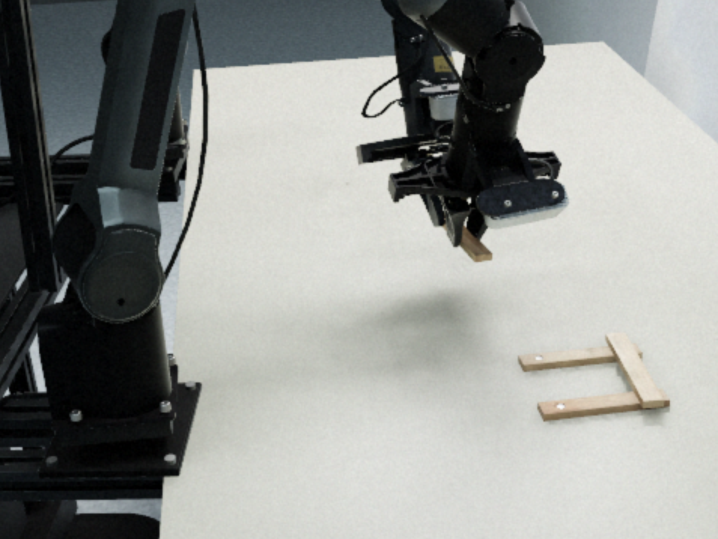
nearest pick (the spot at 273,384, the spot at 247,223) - the spot at 273,384
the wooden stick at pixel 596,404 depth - 0.897 metres
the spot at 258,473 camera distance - 0.843 metres
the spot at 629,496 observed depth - 0.804 metres
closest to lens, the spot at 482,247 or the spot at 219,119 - the spot at 482,247
